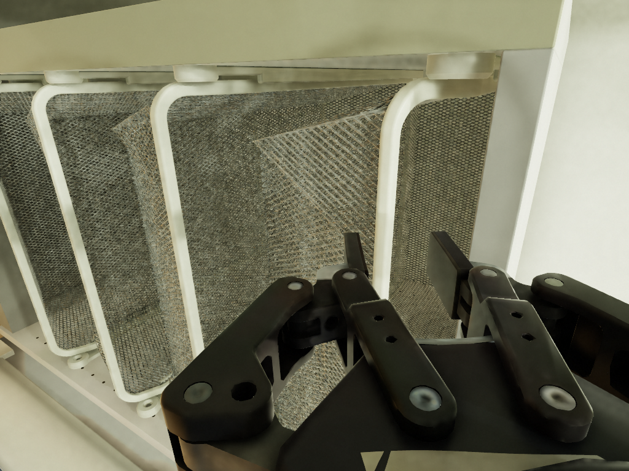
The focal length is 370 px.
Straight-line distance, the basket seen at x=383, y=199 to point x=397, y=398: 5.7 inches.
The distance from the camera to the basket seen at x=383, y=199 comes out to 8.1 inches.
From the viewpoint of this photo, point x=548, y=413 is 2.7 inches away.
